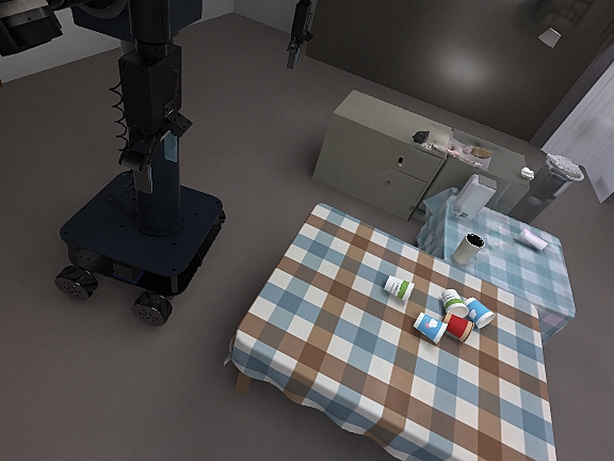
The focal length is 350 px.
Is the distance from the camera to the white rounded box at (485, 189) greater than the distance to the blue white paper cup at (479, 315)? yep
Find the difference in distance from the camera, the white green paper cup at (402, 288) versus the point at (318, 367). roughly 0.20 metres
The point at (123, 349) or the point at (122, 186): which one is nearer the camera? the point at (123, 349)
